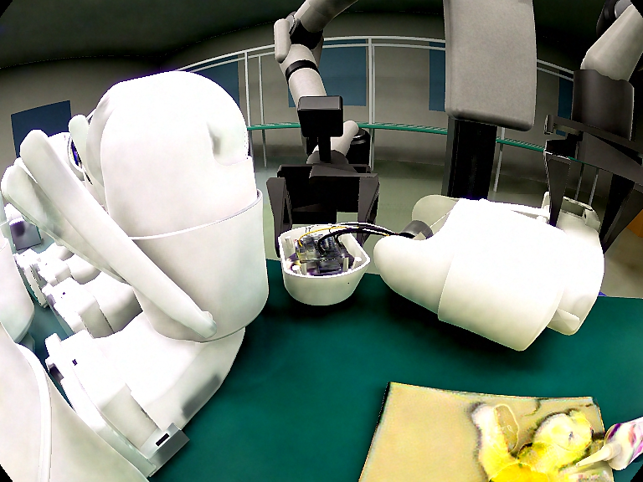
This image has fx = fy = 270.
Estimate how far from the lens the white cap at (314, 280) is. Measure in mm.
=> 185 mm
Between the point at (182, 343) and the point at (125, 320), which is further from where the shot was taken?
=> the point at (125, 320)
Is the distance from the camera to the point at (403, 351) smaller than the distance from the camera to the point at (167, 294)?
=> no
